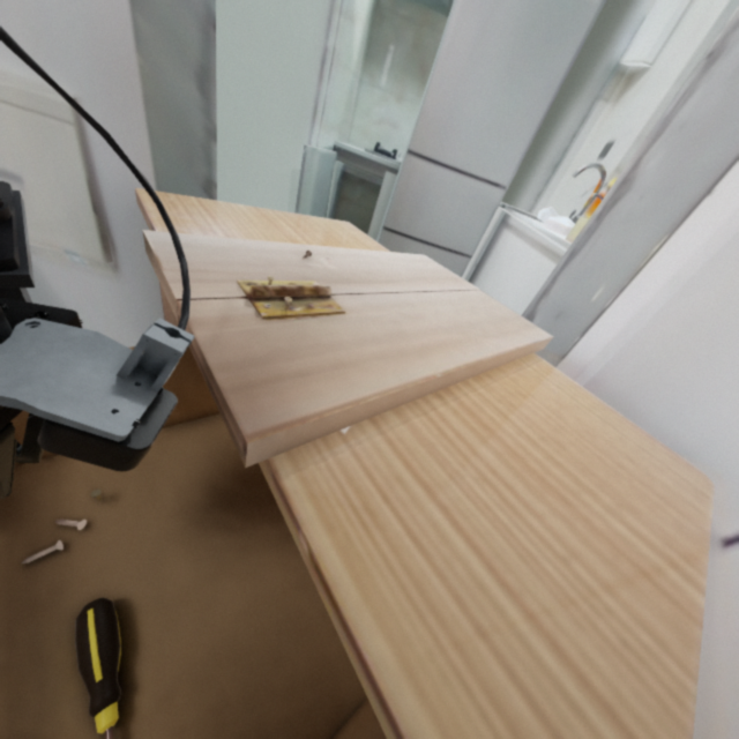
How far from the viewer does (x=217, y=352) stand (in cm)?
23.8

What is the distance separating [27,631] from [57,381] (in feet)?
0.850

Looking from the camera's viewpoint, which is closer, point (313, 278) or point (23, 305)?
point (23, 305)

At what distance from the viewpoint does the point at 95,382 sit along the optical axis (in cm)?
14.1

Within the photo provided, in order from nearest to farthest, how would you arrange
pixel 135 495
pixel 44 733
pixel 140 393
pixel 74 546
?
pixel 140 393
pixel 44 733
pixel 74 546
pixel 135 495

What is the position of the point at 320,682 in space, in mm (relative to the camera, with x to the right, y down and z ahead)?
(-43, 276, 257)

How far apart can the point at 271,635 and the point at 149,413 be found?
25.2 centimetres

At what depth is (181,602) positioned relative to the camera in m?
0.269

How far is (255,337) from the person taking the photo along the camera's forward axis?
268 millimetres

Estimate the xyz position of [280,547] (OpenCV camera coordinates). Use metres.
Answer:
(-0.100, 0.199, 0.326)

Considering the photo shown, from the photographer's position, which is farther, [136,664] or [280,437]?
[136,664]

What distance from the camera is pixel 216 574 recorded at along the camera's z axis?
292 mm

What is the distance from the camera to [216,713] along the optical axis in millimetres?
228

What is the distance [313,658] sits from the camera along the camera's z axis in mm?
268

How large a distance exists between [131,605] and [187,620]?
0.166 ft

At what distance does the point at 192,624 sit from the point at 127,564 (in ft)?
0.278

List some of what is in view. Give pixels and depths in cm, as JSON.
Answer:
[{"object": "brass hinge", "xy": [315, 301], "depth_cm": 34.6}, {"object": "wooden board", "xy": [343, 267], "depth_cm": 46.7}]

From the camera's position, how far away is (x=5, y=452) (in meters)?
0.149
